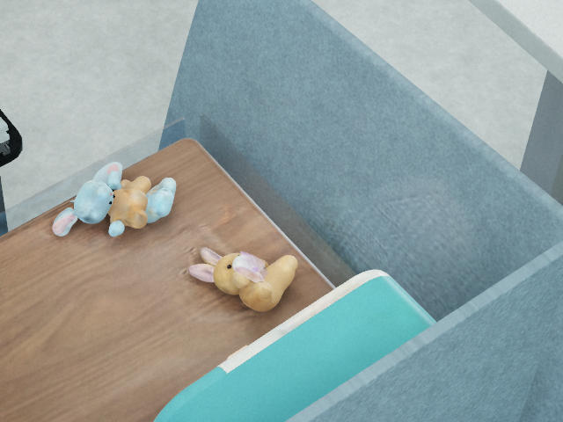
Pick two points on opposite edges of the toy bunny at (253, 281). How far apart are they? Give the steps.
Physical span ≈ 8.0 cm
Edge pixels: (193, 276), (289, 284)
Span in the image = √((289 − 193)² + (284 − 276)²) = 96 px
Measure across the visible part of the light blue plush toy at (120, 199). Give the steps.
Physical span ≈ 8.3 cm
Edge pixels: (74, 199), (173, 199)
Span in the image = 173 − 74 = 99 px
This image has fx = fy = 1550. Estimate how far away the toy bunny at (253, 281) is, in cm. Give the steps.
Depth = focal length × physical span / span in the image = 1550 × 8.0 / 96 = 129.2 cm
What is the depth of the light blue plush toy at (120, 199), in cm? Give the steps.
Depth = focal length × physical span / span in the image = 1550 × 8.3 / 99 = 129.9 cm
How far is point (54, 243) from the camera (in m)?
1.298
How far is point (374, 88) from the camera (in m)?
1.238
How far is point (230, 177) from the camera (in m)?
1.356
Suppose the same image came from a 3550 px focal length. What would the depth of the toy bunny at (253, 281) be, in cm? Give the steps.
Depth = focal length × physical span / span in the image = 3550 × 8.0 / 96 = 295.8 cm
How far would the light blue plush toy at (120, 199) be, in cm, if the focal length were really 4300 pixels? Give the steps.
Depth = focal length × physical span / span in the image = 4300 × 8.3 / 99 = 360.5 cm
